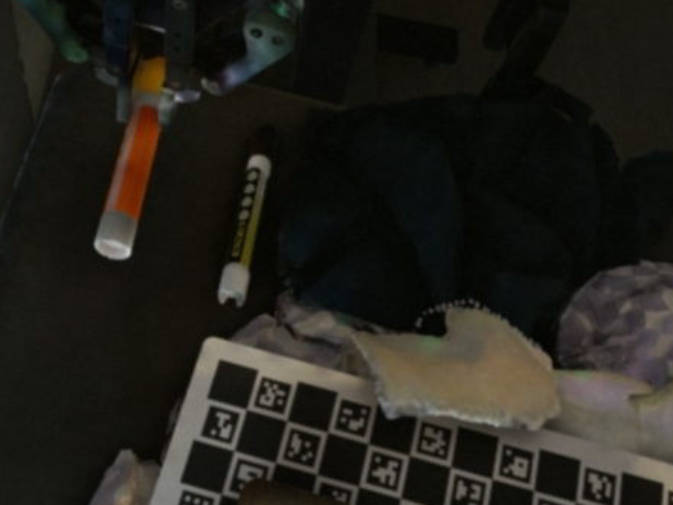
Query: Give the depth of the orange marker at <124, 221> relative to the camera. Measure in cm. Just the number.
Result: 37.9
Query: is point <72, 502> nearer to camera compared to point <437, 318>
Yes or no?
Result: yes
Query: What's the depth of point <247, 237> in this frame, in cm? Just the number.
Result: 45.7
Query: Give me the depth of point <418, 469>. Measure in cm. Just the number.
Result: 38.1
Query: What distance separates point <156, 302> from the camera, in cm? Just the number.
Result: 43.7
